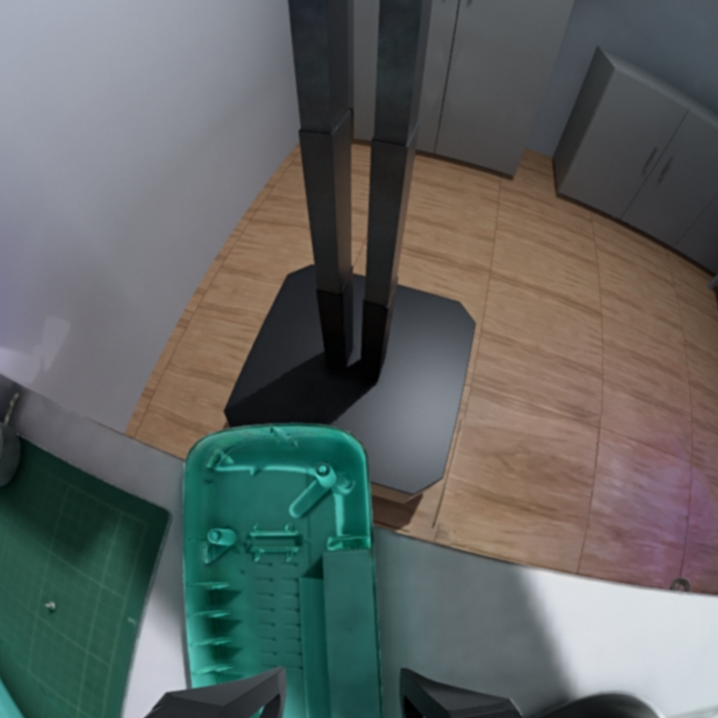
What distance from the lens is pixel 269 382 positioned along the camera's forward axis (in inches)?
40.48

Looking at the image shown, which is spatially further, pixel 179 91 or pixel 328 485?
pixel 179 91

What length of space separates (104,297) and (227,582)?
1.112 m

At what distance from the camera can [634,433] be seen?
1233 millimetres

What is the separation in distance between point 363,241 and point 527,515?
4.091 feet

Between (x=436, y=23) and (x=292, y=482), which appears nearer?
(x=292, y=482)

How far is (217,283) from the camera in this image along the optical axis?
1508 mm

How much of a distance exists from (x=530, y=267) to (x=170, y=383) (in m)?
1.561

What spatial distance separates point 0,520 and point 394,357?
97.0 cm

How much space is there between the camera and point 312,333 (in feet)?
3.612

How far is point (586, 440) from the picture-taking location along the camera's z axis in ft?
4.003

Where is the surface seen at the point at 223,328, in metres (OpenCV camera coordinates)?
(-0.514, -0.126, 1.407)

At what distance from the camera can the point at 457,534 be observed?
107.9 cm

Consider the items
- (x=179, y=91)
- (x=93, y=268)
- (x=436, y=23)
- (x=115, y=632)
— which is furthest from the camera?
(x=436, y=23)

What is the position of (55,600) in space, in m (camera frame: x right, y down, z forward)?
(-0.202, 0.150, 0.160)

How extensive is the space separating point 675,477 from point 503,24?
2.002 m

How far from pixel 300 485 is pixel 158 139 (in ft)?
4.123

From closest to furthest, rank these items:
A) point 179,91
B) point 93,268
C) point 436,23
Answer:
point 93,268 → point 179,91 → point 436,23

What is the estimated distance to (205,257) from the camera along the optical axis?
149.3 centimetres

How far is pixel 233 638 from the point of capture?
0.162 m

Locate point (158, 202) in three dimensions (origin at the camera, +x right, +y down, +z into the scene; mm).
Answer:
(-656, -542, 1100)

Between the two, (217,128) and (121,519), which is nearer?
(121,519)

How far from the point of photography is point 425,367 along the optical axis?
105.5 cm
